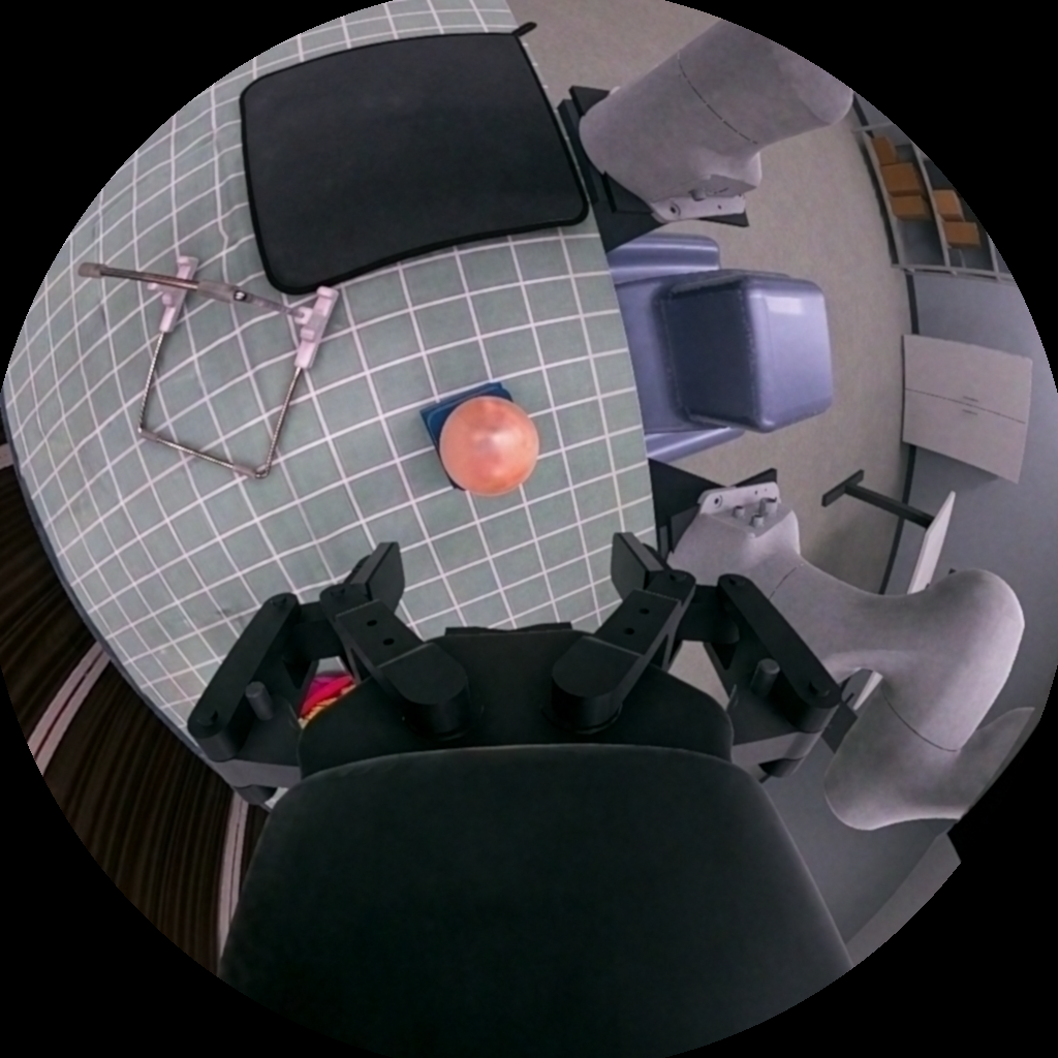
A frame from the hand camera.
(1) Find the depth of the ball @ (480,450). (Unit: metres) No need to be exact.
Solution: 0.20 metres
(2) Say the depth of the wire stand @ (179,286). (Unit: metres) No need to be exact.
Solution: 0.09 metres
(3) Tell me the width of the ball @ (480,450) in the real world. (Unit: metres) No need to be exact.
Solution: 0.06 metres
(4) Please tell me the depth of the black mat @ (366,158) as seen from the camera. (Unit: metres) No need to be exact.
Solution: 0.18 metres
